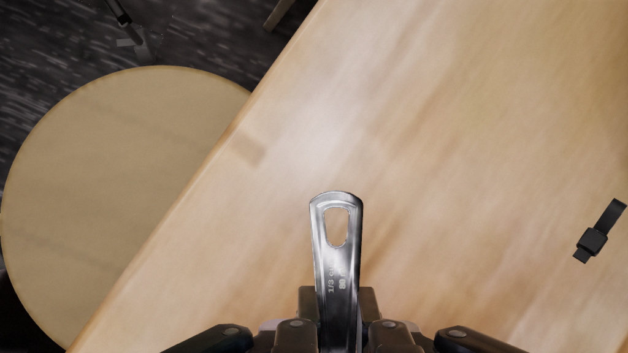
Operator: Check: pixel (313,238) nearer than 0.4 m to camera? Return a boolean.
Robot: True
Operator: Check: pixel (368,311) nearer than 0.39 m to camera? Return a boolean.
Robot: True
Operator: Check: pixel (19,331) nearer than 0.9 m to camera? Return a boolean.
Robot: False
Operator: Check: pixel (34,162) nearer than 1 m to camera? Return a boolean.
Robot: True
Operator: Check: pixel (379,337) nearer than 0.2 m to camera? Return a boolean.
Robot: True
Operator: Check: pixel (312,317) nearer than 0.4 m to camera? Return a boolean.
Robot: True
